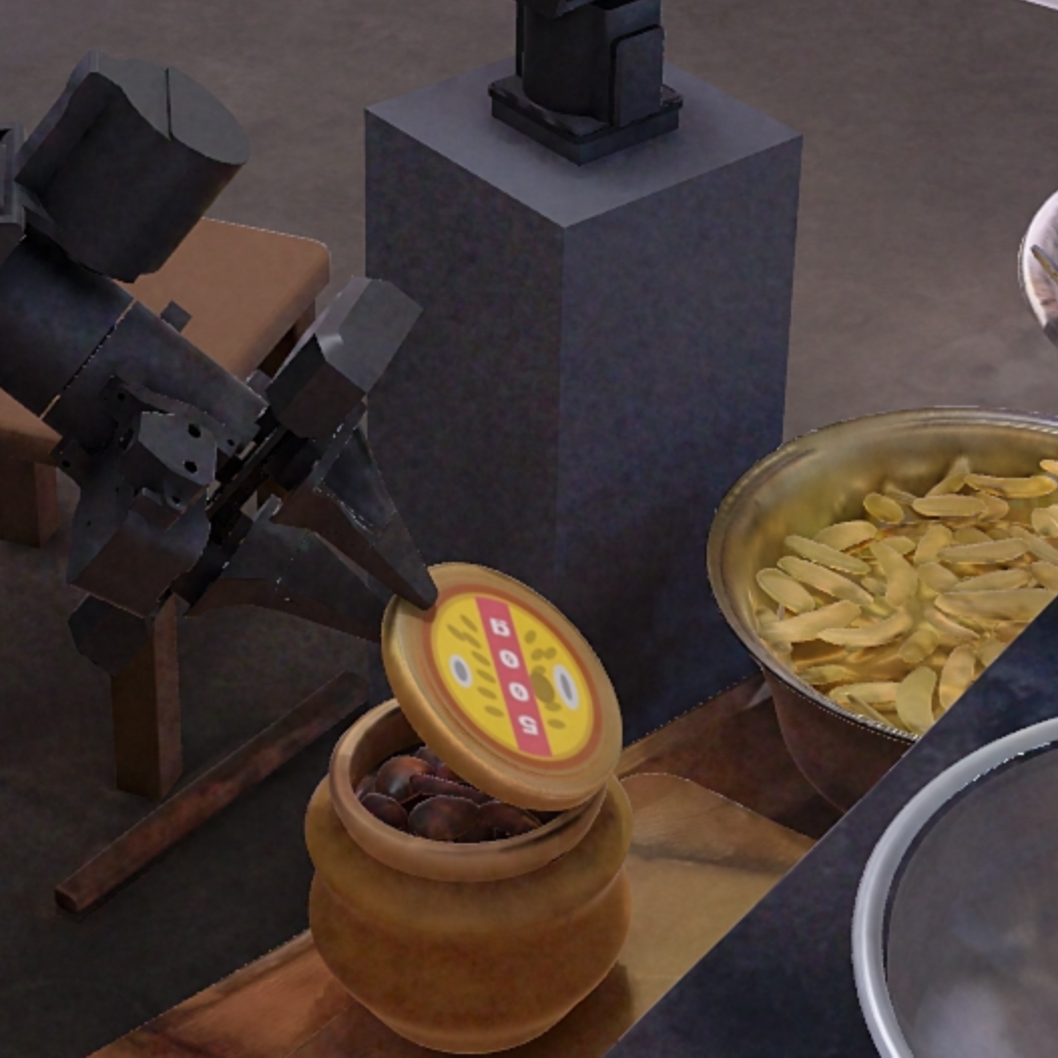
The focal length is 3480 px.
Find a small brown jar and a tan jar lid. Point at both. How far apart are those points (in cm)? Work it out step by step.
Small brown jar: at (526, 924), depth: about 129.9 cm
Tan jar lid: at (543, 691), depth: about 130.9 cm
Gap across the image: about 8.6 cm
Depth gap = 130.9 - 129.9 = 1.0 cm
Distance = sqrt(gap across the image^2 + depth gap^2) = sqrt(8.6^2 + 1.0^2) = 8.7 cm
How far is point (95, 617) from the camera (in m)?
1.306
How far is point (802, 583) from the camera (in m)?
1.563
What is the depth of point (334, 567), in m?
1.314
